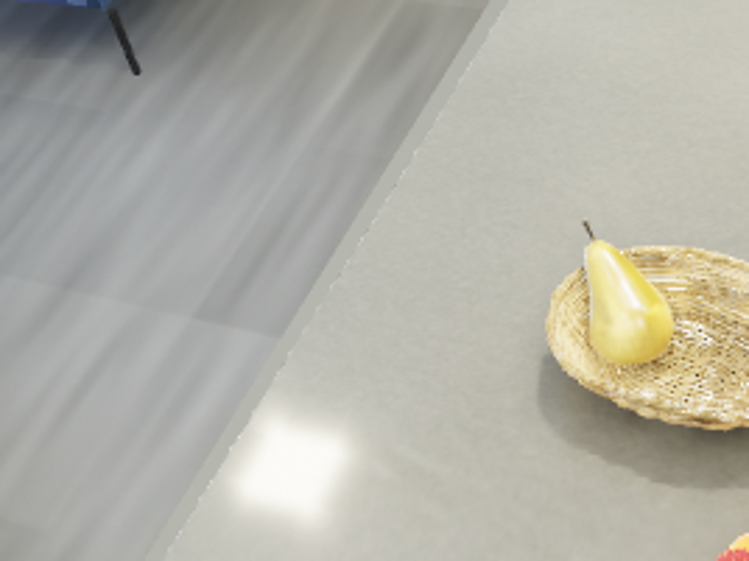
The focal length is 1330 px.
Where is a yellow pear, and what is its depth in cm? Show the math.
Position in the image: (641, 322)
Opposite edges: (589, 294), (656, 289)
Size in pixels = sqrt((656 - 589)^2 + (294 - 289)^2) = 67 px
Physical size: about 5.2 cm
Depth = focal length * physical size / size in pixels = 1330 * 5.2 / 67 = 103.2 cm
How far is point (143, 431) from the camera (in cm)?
236.8
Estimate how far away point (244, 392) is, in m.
2.381
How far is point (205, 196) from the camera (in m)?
2.715
